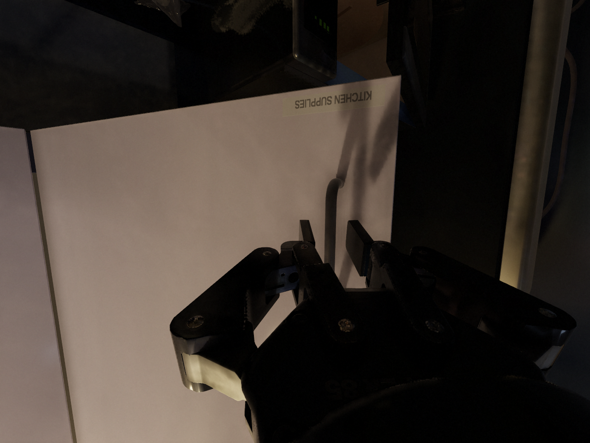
I'm trying to figure out if point (560, 274) or point (69, 152) is closer to the camera. Which? Reply in plain English.

Of point (560, 274) and point (69, 152), the shallower in depth is point (69, 152).

Point (291, 359) nearer to the lens than point (111, 139)? (yes/no)

Yes

0.5 meters: is point (164, 234) farther than that from the camera? (yes/no)

No

What's the distance from my viewpoint to point (275, 282)? Reply in plain English.

In this image, the depth of point (275, 282) is roughly 0.118 meters.

point (234, 93) further than 0.4 meters from cam
(yes/no)

Yes

Distance of point (69, 152) relative to point (275, 282)? Reply in plain English.

Taking depth into account, point (275, 282) and point (69, 152) are 0.358 meters apart.

